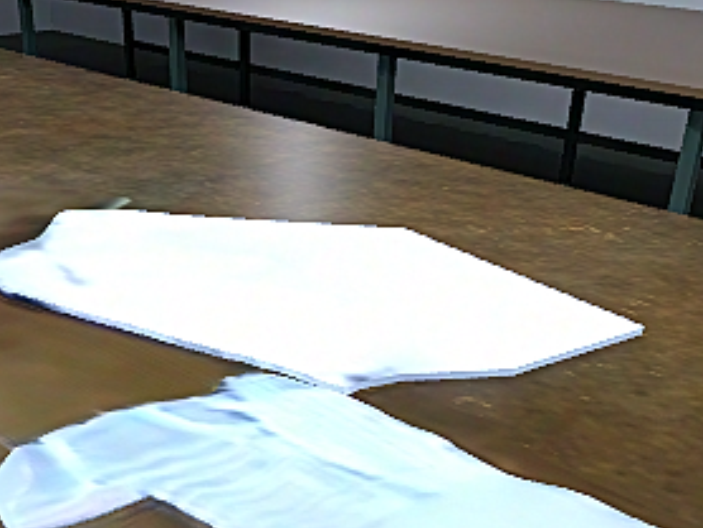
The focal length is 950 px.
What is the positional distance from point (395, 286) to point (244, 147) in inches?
30.48

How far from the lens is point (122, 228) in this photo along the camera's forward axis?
1.448 m

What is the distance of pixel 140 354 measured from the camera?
3.540 ft

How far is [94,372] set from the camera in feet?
3.391

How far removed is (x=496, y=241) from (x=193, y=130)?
843 mm

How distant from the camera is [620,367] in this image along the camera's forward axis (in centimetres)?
110.7

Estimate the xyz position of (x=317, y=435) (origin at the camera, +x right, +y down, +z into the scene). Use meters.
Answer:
(-0.034, 0.169, 0.918)

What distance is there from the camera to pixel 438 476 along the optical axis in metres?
0.865

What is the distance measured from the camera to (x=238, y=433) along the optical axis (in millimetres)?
916

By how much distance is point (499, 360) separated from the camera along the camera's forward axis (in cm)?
108.9

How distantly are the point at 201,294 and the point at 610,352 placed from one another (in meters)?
0.515

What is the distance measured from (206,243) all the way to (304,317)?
0.291 metres

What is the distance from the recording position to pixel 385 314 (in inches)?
47.01

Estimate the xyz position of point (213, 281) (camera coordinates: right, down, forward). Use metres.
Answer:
(-0.184, 0.025, 1.269)

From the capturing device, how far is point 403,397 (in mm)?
1013

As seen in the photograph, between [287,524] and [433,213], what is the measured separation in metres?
0.902

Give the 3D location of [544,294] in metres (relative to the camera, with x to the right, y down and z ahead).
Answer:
(0.256, 0.043, 1.280)
